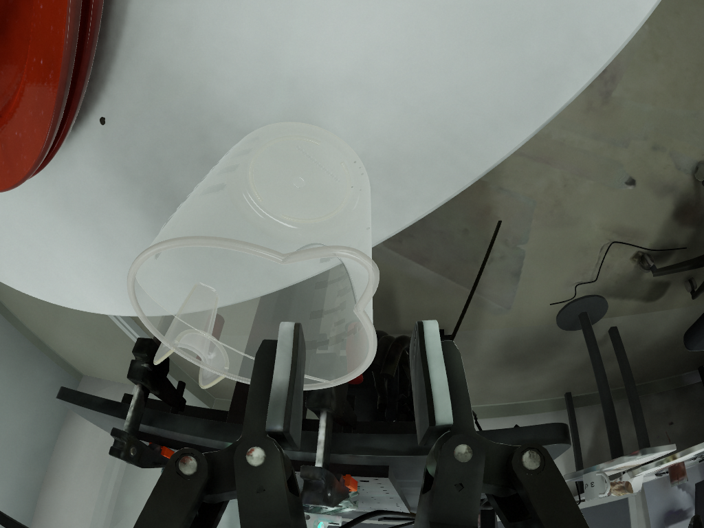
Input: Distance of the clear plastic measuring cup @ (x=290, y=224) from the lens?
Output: 9.0 cm
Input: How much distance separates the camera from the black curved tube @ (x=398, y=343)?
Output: 42.3 cm
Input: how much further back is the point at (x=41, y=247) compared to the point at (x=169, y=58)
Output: 10.5 cm
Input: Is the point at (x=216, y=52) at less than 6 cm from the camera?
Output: no
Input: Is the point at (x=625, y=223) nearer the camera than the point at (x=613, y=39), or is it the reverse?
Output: the point at (x=613, y=39)
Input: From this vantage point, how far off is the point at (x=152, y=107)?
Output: 14.0 cm
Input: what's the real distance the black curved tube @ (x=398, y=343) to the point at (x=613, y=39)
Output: 37.9 cm
